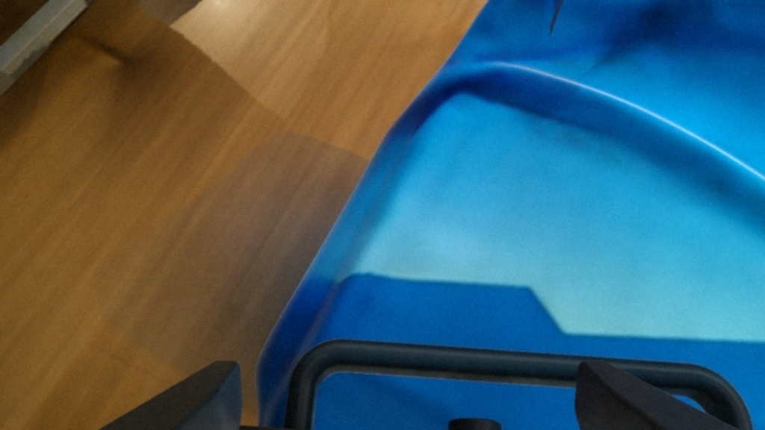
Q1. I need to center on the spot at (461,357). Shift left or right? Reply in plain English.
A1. Hmm, right.

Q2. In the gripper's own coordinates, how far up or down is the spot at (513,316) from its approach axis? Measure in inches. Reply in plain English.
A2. The up/down offset of the spot at (513,316) from the tool axis, in gripper coordinates, is 3.6 inches down.

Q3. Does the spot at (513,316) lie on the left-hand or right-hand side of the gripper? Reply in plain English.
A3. Pretty sure it's right.

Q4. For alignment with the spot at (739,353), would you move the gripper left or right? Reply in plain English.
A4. I'm going with right.

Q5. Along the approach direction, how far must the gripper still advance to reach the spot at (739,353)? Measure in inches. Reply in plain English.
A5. Approximately 8.3 inches.

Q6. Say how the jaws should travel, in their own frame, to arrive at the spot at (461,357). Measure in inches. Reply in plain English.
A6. Shift 0.7 inches right, 1.1 inches down and 2.4 inches forward.

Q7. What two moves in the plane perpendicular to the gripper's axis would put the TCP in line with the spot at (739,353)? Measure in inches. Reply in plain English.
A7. To line the gripper up with the spot at (739,353) in its own frame, it should move 7.5 inches right and 4.2 inches down.

